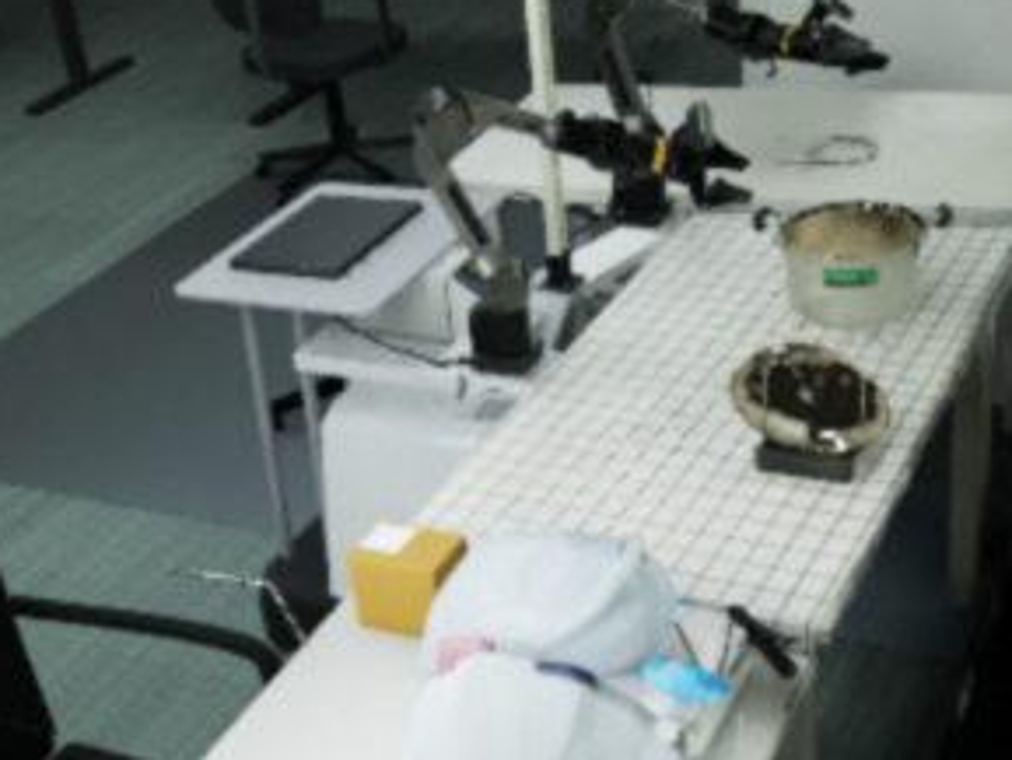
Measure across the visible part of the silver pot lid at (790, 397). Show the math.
Real span ~ 20.5 cm
Edge pixels: (731, 397), (885, 397)
Span in pixels = 885 - 731 = 154 px
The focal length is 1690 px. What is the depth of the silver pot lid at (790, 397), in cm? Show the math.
Distance from the camera = focal length * real span / span in pixels = 1690 * 20.5 / 154 = 225.0 cm
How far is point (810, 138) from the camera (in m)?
3.395
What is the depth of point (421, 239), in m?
3.043
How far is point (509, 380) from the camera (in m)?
2.641
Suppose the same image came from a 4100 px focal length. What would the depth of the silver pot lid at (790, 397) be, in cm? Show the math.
Distance from the camera = focal length * real span / span in pixels = 4100 * 20.5 / 154 = 545.8 cm
